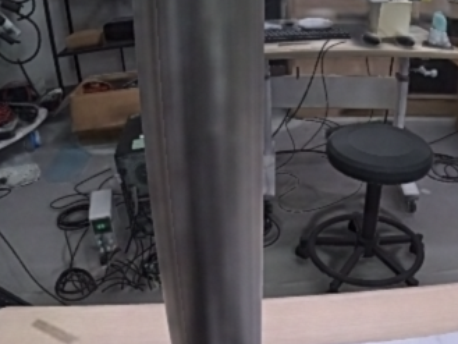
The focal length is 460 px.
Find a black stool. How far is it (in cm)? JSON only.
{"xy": [376, 148], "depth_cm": 118.1}
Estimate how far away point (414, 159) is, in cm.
113.7
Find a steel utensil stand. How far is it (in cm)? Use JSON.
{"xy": [215, 325], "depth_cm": 7.9}
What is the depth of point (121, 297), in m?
1.41
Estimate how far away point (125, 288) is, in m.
1.45
